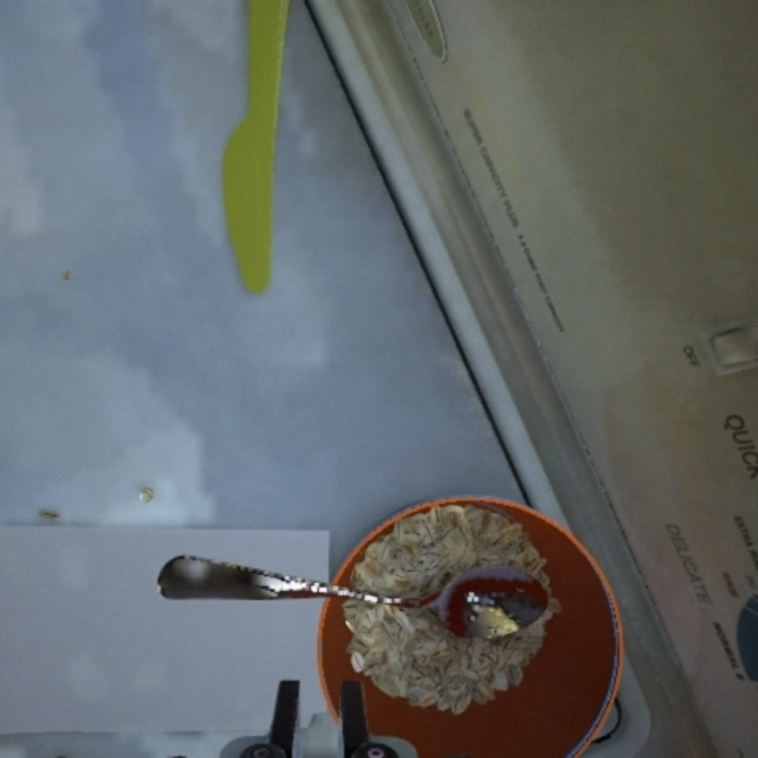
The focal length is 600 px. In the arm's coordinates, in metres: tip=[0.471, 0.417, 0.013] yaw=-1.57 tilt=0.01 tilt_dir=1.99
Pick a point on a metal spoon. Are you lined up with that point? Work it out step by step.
Metal spoon: at (484, 599)
Where the gripper would land: (325, 638)
Gap right in the picture ≈ 0.070 m
Gap up in the picture ≈ 0.008 m
Picture right, in the arm's axes = (cos(yaw), sin(yaw)) = (cos(-1.57), sin(-1.57)) = (0.001, -1.000)
Picture up, in the arm's axes = (-sin(yaw), cos(yaw)) = (1.000, 0.001)
Move = gap right × picture right + gap up × picture up = 0.070 × (0.001, -1.000) + 0.008 × (1.000, 0.001) = (0.008, -0.070) m
Goal = tip + move = (0.471, 0.417) + (0.008, -0.070) = (0.479, 0.347) m
Distance to move = √(0.008² + (-0.070)²) = 0.070 m
Lined up (within 0.02 m)? 0.070 ≥ 0.02, so no
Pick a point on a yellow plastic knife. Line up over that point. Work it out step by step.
Yellow plastic knife: at (240, 187)
Where the gripper would land: (325, 638)
Gap right in the picture ≈ -0.041 m
Gap up in the picture ≈ 0.195 m
Picture right, in the arm's axes = (cos(yaw), sin(yaw)) = (cos(-1.57), sin(-1.57)) = (0.001, -1.000)
Picture up, in the arm's axes = (-sin(yaw), cos(yaw)) = (1.000, 0.001)
Move = gap right × picture right + gap up × picture up = -0.041 × (0.001, -1.000) + 0.195 × (1.000, 0.001) = (0.195, 0.041) m
Goal = tip + move = (0.471, 0.417) + (0.195, 0.041) = (0.666, 0.458) m
Distance to move = √(0.195² + 0.041²) = 0.199 m
Lined up before the move (within 0.02 m)? 0.199 ≥ 0.02, so no
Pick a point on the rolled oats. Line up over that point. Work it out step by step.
Rolled oats: at (409, 627)
Where the gripper would land: (325, 638)
Gap right in the picture ≈ 0.036 m
Gap up in the picture ≈ -0.003 m
Picture right, in the arm's axes = (cos(yaw), sin(yaw)) = (cos(-1.57), sin(-1.57)) = (0.001, -1.000)
Picture up, in the arm's axes = (-sin(yaw), cos(yaw)) = (1.000, 0.001)
Move = gap right × picture right + gap up × picture up = 0.036 × (0.001, -1.000) + (-0.003) × (1.000, 0.001) = (-0.003, -0.036) m
Goal = tip + move = (0.471, 0.417) + (-0.003, -0.036) = (0.468, 0.381) m
Distance to move = √((-0.003)² + (-0.036)²) = 0.036 m
Lined up before the move (within 0.02 m)? 0.036 ≥ 0.02, so no
